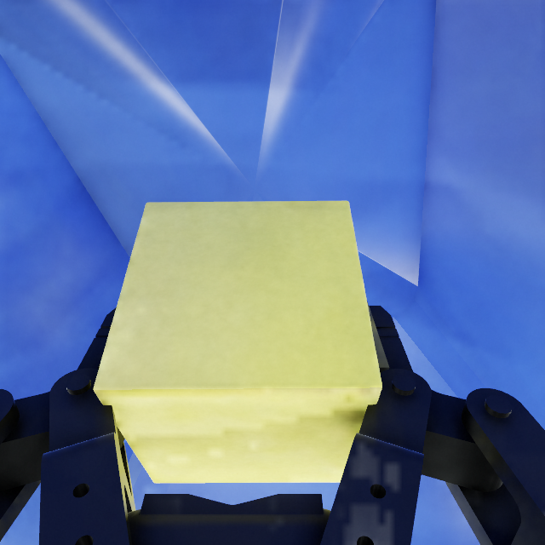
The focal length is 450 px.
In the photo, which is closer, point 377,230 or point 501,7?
point 501,7

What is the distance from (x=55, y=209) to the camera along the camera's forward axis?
18.5cm

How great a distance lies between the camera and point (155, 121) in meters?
0.168

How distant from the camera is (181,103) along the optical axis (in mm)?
163

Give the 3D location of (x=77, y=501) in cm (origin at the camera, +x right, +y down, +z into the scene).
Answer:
(-3.1, 3.6, 7.0)

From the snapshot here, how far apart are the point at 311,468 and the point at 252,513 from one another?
5.2cm

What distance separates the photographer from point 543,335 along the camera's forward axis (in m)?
0.181

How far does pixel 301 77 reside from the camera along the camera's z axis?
155 millimetres

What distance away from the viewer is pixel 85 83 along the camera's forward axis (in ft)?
0.517

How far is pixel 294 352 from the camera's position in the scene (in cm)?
9.4

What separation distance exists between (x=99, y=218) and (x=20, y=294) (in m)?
0.045

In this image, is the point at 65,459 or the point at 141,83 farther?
the point at 141,83

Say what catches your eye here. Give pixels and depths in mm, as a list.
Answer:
- yellow block (261, 290): 105 mm

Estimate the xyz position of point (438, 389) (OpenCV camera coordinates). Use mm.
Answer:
(94, 66, 254)

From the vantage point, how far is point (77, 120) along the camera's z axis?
6.62 inches

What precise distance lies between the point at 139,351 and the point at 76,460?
0.024m

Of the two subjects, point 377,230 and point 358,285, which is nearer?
point 358,285

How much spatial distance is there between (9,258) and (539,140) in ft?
0.627
